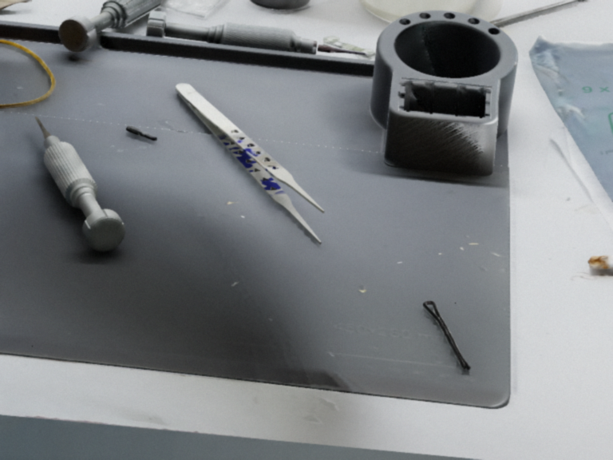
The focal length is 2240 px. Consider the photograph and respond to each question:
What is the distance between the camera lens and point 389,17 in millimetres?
1185

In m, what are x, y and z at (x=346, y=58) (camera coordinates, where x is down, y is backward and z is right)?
(-0.087, -1.132, 0.020)

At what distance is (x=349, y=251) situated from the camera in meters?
0.980

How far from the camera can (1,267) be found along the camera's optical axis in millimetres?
945

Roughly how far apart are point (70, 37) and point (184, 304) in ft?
0.757

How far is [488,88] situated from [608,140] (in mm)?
67

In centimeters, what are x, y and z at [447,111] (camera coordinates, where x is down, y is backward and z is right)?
(-5.6, -106.5, 6.7)

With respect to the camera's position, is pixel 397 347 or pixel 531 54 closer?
pixel 397 347

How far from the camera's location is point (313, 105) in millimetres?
1100

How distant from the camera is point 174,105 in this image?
1087 mm

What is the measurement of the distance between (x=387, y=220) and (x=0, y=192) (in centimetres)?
17.4

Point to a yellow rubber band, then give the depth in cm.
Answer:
[41,99], 107.7 cm

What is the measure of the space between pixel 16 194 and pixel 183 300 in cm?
11.0

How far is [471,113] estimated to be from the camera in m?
1.064

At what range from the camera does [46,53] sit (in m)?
1.125

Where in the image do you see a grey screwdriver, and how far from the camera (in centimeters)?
(234, 31), 113.5 centimeters

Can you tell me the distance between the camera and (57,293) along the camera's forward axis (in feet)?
3.057

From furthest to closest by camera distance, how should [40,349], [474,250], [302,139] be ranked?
[302,139], [474,250], [40,349]

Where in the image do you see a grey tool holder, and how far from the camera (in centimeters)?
(451, 58), 111.4 centimeters

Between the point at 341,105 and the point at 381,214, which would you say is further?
the point at 341,105
